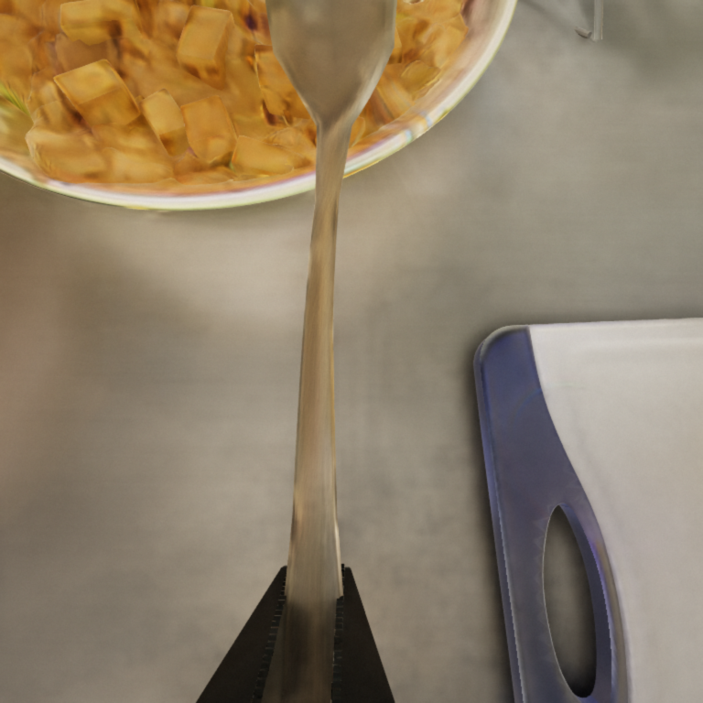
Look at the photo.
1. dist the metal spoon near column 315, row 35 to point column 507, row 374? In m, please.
0.128 meters.
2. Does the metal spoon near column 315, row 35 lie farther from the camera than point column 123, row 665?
No.
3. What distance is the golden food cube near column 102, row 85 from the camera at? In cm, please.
13.6 centimeters.
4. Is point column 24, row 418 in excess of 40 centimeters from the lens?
No.
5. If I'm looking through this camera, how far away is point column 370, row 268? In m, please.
0.171 meters.
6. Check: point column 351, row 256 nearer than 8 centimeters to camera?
No.
